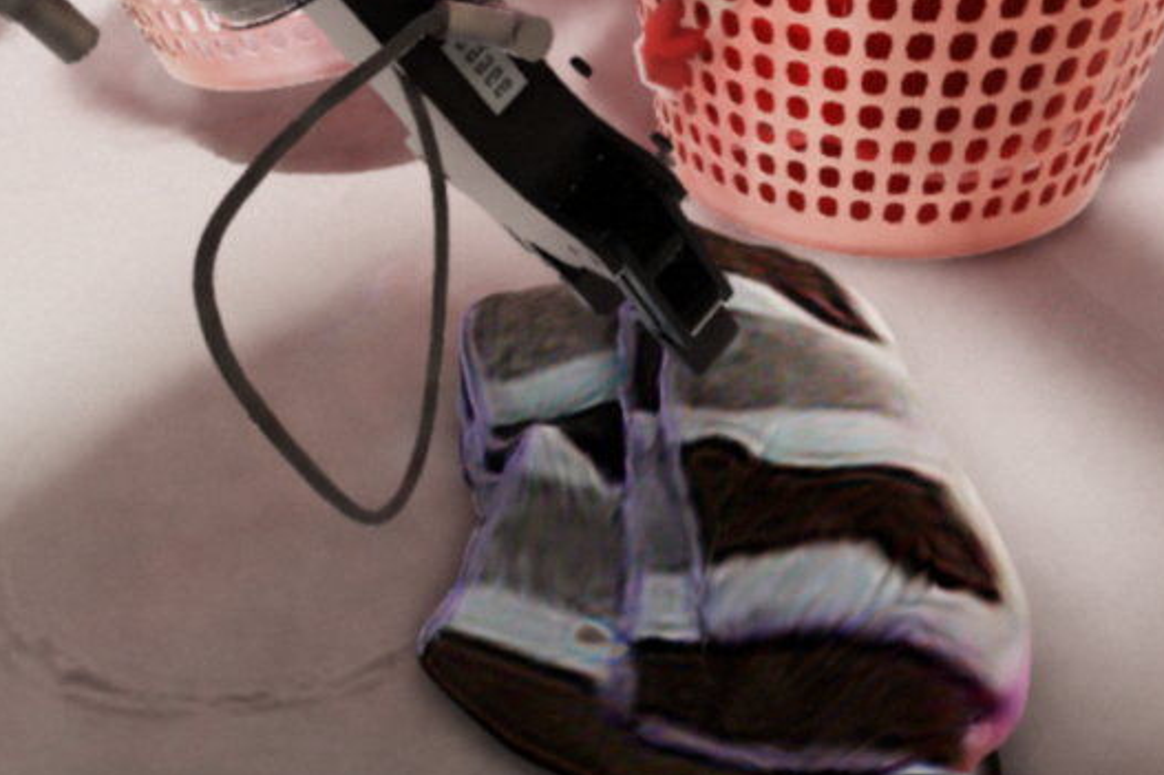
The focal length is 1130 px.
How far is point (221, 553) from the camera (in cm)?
35.2
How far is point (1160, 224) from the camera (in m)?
0.470
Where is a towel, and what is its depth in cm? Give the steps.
Position in the image: (796, 676)
Opposite edges: (475, 509), (1020, 584)
Size in pixels = √((1020 - 475)² + (584 - 509)²) = 550 px
Actual size ≈ 14.8 cm
Depth = focal length · actual size / size in pixels = 1130 · 14.8 / 550 = 30.4 cm
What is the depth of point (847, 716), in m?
0.268
